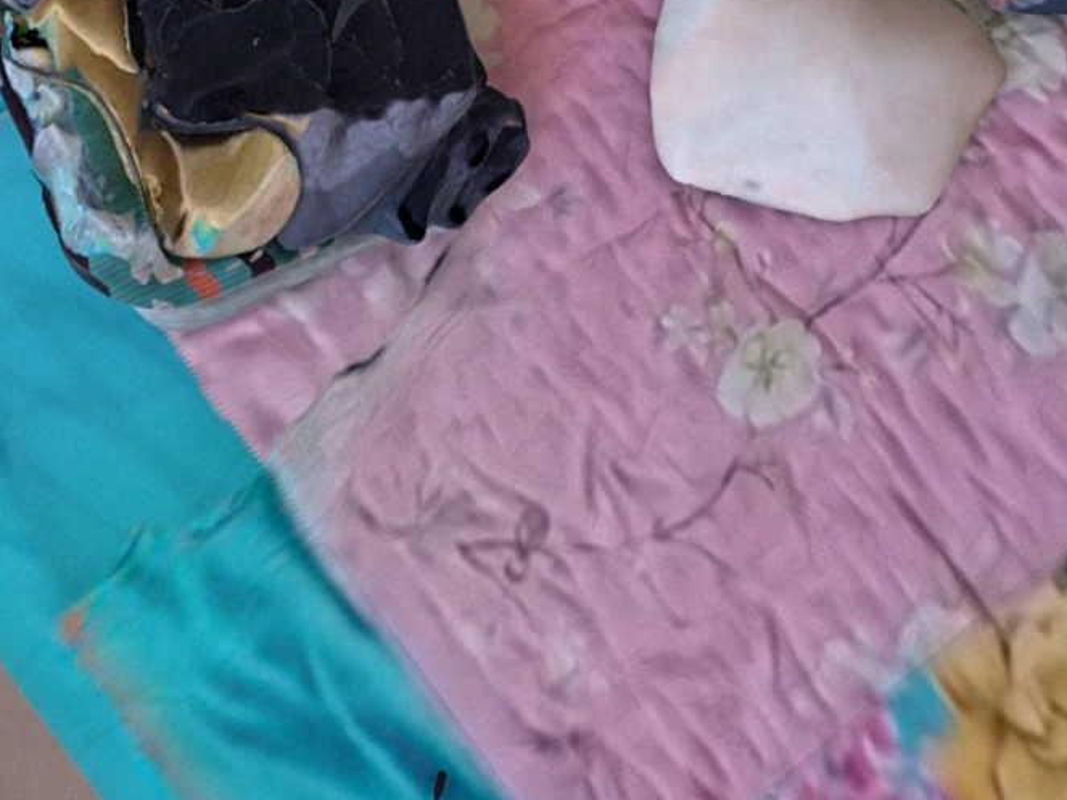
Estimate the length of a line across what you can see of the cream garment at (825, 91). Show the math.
Actual span ≈ 26.4 cm
Edges: (660, 18), (962, 152)
Span in the image = √((962 − 660)² + (152 − 18)²) = 330 px
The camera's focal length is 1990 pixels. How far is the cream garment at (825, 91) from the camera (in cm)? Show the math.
Distance = focal length × actual span ÷ span in the image = 1990 × 26.4 ÷ 330 = 159.2 cm
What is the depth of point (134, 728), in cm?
143.8
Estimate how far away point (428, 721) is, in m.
1.470
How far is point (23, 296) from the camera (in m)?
1.505
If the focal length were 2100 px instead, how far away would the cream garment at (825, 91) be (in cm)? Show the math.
Distance = focal length × actual span ÷ span in the image = 2100 × 26.4 ÷ 330 = 168.0 cm
